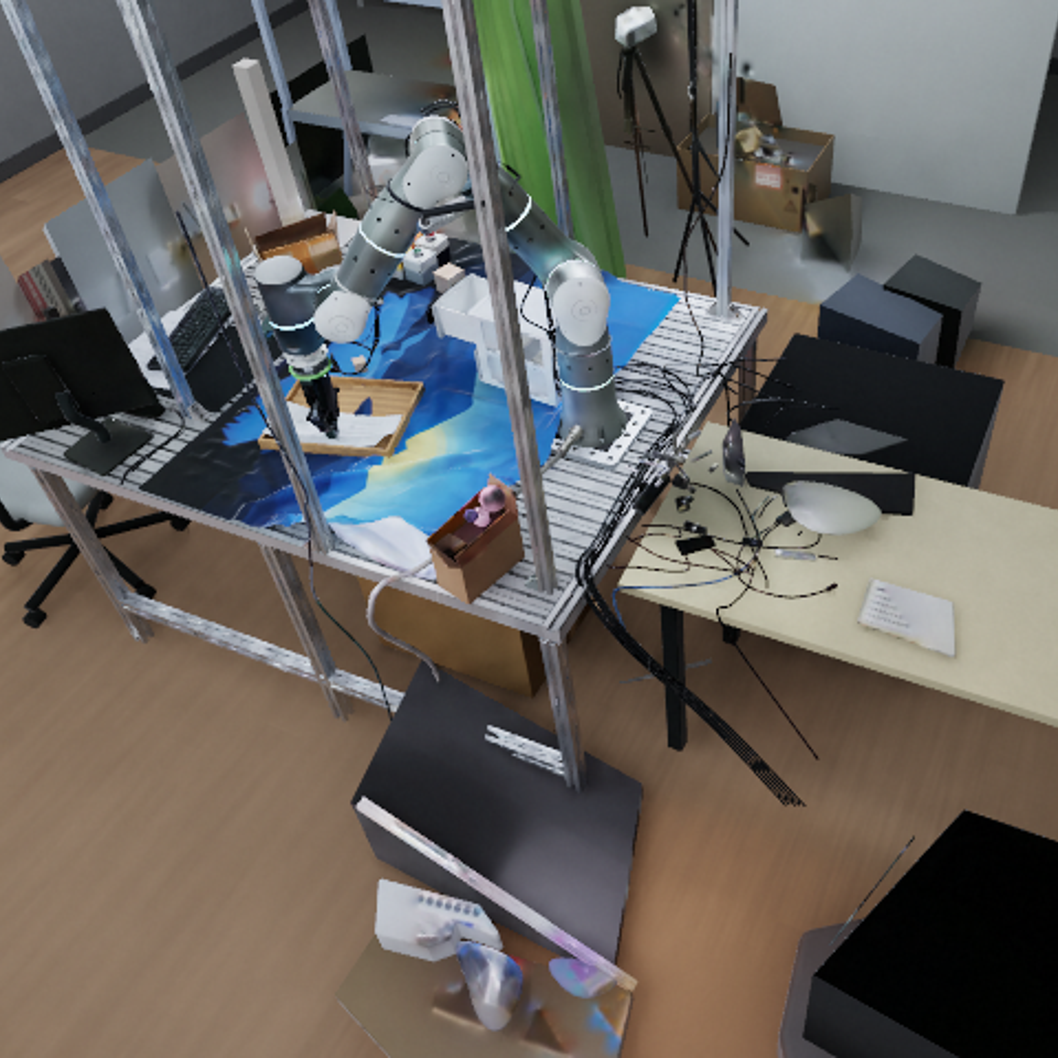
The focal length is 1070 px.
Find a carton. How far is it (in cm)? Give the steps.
Pixel: (474, 563)
Endpoints: (438, 586), (517, 504)
Apparent size = sqrt((517 - 438)^2 + (586 - 504)^2) = 114 px
Actual size ≈ 23.4 cm
Distance = focal length * actual size / apparent size = 1070 * 23.4 / 114 = 219.6 cm
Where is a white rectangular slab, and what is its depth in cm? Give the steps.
Pixel: (918, 627)
Endpoints: (864, 600), (954, 630)
Apparent size = sqrt((954 - 864)^2 + (630 - 600)^2) = 95 px
Actual size ≈ 18.7 cm
Distance = focal length * actual size / apparent size = 1070 * 18.7 / 95 = 210.6 cm
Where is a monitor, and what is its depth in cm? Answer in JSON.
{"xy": [45, 355], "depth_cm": 236.2}
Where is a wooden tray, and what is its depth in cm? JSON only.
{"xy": [351, 393], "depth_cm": 265.9}
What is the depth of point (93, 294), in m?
3.795
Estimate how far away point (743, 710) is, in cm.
288.0
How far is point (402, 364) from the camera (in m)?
2.746
